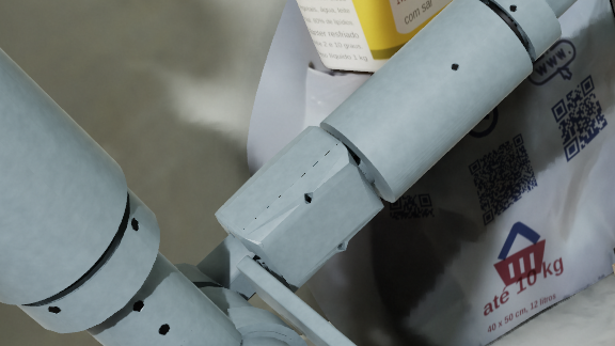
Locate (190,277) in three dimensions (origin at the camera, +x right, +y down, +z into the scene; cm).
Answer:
(-5.5, 4.9, 85.2)

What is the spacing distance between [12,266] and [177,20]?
0.492 meters

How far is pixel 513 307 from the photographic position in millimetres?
1215

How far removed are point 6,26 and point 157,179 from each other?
0.492ft

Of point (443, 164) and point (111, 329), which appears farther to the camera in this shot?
point (443, 164)

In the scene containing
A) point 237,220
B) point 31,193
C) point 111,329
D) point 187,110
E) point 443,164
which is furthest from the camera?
point 187,110

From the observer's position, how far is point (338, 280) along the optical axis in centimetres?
121.4

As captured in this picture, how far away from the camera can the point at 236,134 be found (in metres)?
1.212

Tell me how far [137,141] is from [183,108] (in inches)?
1.54

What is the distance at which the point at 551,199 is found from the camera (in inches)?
45.97

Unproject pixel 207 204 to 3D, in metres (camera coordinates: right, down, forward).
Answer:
(-0.066, 0.021, 1.209)

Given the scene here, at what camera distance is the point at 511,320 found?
1222 mm

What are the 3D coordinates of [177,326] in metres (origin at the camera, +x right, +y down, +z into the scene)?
(-0.054, 0.064, 0.763)

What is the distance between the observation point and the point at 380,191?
894 millimetres

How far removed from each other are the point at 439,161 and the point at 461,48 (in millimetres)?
245

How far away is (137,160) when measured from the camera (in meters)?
1.169

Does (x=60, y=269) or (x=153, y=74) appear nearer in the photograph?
(x=60, y=269)

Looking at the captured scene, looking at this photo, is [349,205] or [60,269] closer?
[60,269]

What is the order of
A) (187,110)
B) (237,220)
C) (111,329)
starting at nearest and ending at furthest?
1. (111,329)
2. (237,220)
3. (187,110)

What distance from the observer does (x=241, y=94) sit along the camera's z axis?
1.209 metres

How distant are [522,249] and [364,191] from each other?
1.086 ft

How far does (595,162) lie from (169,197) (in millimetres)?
281

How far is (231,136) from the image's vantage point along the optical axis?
121.0 cm
